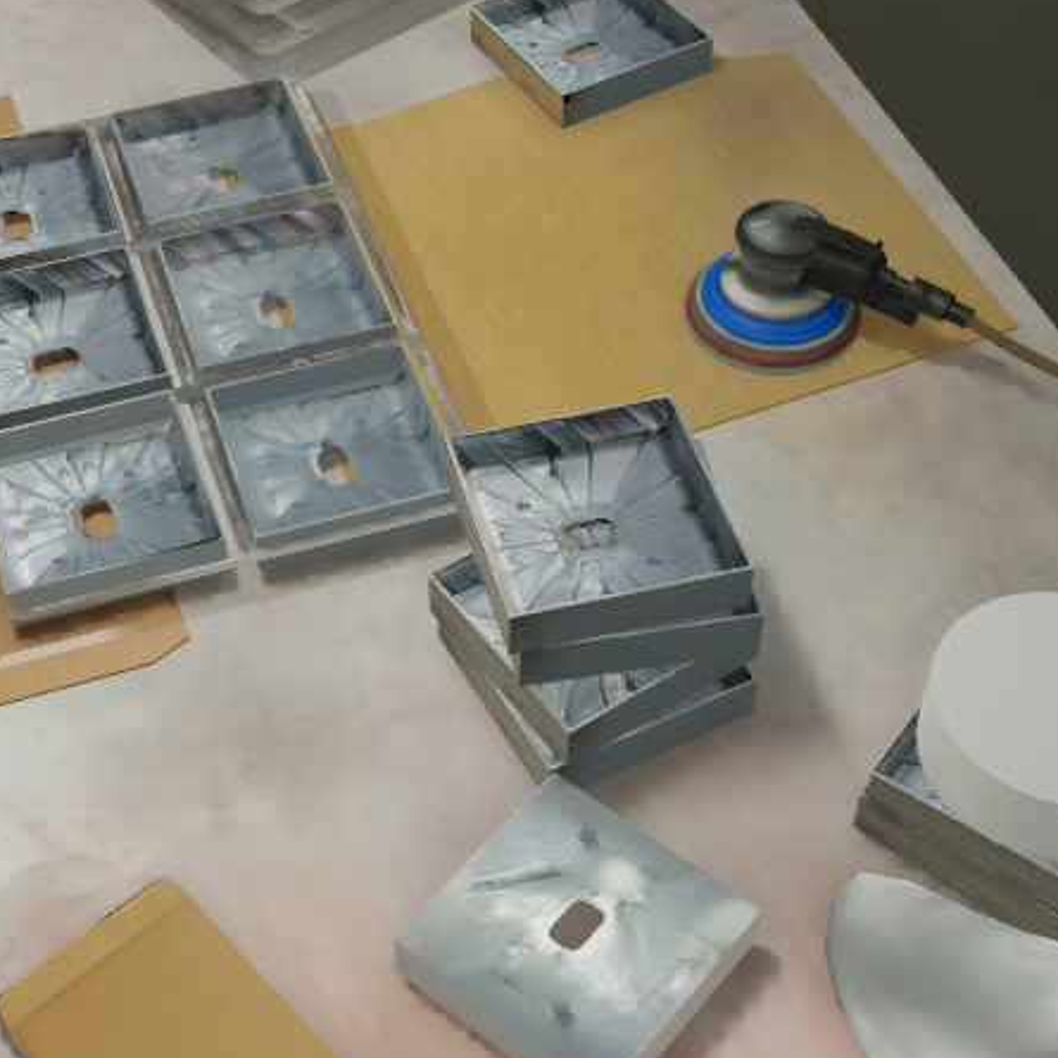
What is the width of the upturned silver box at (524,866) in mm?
135 millimeters wide.
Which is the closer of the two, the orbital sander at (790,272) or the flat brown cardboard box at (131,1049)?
The flat brown cardboard box, I think.
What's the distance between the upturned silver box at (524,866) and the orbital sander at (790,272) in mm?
It comes to 461 millimeters.
